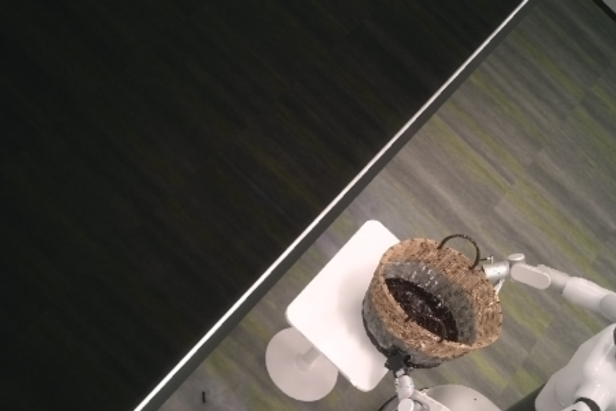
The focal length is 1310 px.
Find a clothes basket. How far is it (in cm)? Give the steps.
Location: (423, 333)
Endpoints: (362, 325), (485, 278)
Apparent span = sqrt((485 - 362)^2 + (325 - 278)^2) = 132 px
True span: about 43.9 cm
Depth = focal length * true span / apparent span = 1310 * 43.9 / 132 = 435.7 cm
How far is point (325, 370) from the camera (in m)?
4.979
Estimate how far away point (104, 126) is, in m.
5.038
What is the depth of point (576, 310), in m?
5.727
